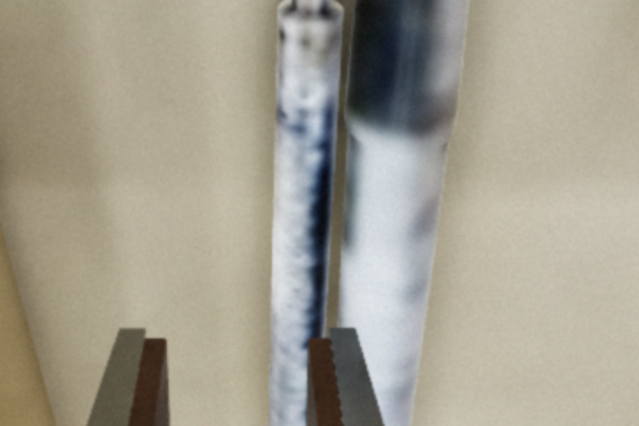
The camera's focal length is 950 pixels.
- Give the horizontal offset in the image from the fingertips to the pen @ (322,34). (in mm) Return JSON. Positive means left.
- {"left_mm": -14}
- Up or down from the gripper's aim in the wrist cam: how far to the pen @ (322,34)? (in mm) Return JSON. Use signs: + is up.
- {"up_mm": 41}
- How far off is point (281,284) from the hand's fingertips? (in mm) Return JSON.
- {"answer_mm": 56}
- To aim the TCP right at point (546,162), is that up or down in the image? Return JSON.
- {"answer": "up"}
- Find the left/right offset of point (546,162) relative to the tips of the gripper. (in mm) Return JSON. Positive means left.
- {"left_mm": -59}
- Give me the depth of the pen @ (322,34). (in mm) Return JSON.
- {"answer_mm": 157}
